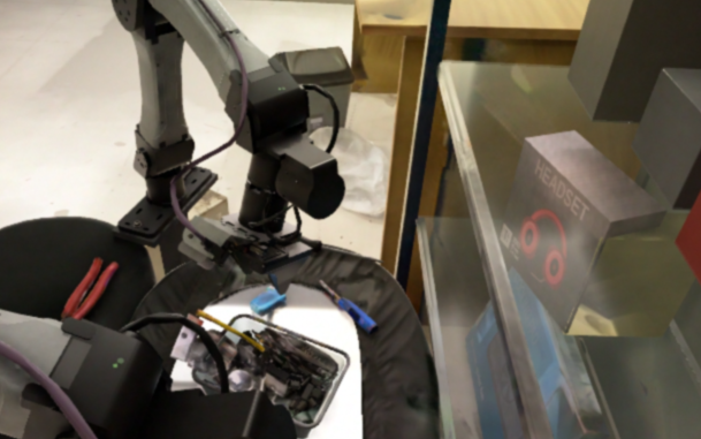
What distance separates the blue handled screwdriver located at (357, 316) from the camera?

853 mm

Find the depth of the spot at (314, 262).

949 mm

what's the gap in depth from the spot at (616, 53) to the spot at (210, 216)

746 mm

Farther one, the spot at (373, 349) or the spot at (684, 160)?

The spot at (373, 349)

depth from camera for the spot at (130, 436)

386 mm

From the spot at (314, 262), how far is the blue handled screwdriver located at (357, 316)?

135 mm

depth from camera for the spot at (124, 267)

972 mm

